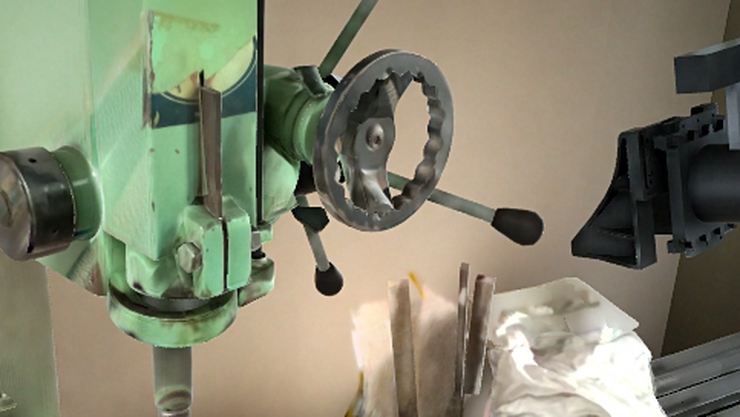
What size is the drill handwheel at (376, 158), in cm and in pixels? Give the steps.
Actual size ≈ 13.3 cm
Edges: (354, 228), (412, 53)
Apparent size = √((412 - 354)² + (228 - 53)²) = 184 px
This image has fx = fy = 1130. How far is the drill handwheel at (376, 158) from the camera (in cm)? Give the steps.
Distance from the camera = focal length × actual size / apparent size = 1130 × 13.3 / 184 = 81.7 cm
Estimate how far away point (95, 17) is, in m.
0.781
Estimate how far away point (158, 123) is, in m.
0.773
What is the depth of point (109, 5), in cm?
76.3
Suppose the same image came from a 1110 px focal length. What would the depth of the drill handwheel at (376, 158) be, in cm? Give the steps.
Distance from the camera = focal length × actual size / apparent size = 1110 × 13.3 / 184 = 80.2 cm
